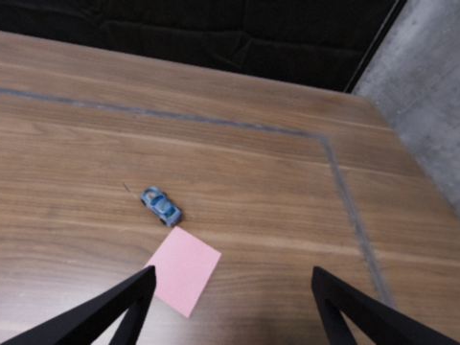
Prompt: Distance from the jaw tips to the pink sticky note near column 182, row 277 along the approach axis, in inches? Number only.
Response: 3.8

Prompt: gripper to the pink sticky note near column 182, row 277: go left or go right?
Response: left

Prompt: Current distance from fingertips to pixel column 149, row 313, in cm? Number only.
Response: 16.2

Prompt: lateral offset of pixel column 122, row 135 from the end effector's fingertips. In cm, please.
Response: 21.5 left

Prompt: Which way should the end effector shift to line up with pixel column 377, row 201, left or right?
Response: right

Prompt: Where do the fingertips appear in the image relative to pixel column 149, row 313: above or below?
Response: above

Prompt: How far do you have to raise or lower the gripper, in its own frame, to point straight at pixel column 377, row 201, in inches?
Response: 2.0 down

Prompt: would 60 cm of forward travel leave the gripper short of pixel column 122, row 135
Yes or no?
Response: no

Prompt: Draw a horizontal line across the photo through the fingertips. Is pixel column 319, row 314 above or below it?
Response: below

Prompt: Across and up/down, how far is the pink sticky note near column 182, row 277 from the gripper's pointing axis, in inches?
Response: 2.5 left, then 3.8 down

